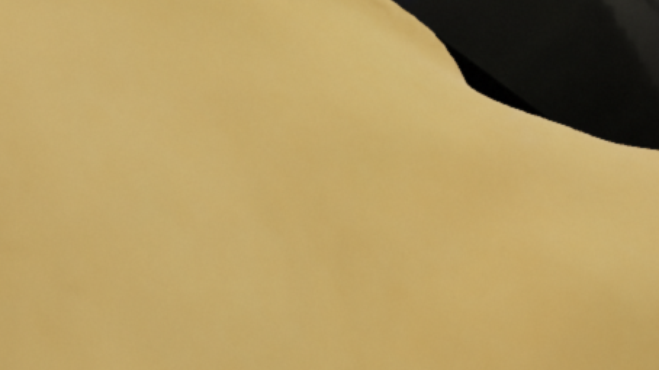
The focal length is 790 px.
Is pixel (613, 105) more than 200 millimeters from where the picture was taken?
yes
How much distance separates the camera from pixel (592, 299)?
98 millimeters
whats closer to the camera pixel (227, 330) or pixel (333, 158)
pixel (227, 330)
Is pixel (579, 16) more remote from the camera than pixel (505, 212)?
yes
